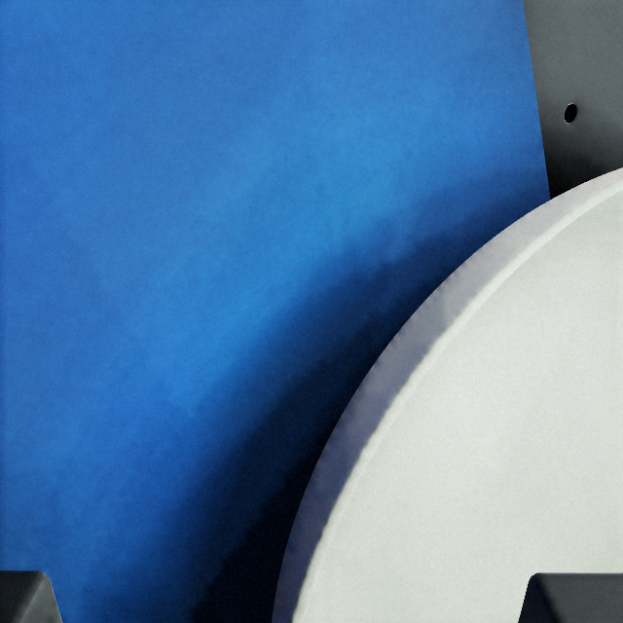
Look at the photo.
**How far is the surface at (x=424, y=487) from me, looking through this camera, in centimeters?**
17.8 cm.

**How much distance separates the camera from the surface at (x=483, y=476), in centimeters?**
19.0 cm.

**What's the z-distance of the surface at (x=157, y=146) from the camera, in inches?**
4.6 in.

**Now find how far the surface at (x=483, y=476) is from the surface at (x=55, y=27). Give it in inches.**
5.6 in.

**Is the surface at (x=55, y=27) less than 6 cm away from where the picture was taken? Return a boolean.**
False

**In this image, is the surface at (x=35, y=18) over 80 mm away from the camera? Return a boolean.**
True

